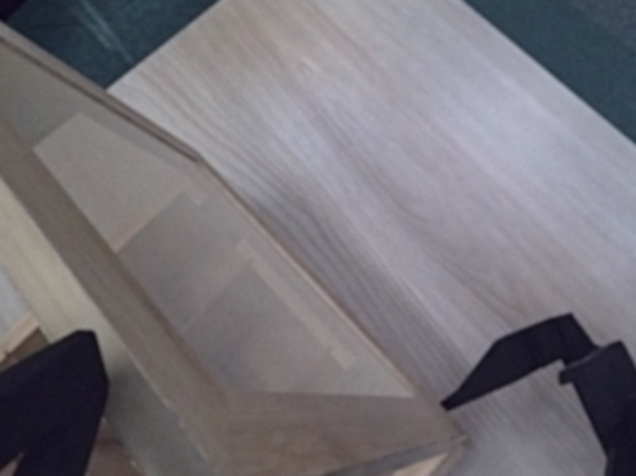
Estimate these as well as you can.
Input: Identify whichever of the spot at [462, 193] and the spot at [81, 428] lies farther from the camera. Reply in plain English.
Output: Seen from the camera, of the spot at [462, 193] and the spot at [81, 428] the further one is the spot at [462, 193].
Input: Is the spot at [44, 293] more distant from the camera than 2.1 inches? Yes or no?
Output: Yes.
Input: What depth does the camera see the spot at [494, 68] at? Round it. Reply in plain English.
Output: In this image, the depth of the spot at [494, 68] is roughly 18 inches.
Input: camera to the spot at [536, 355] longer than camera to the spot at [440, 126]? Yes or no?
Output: No.
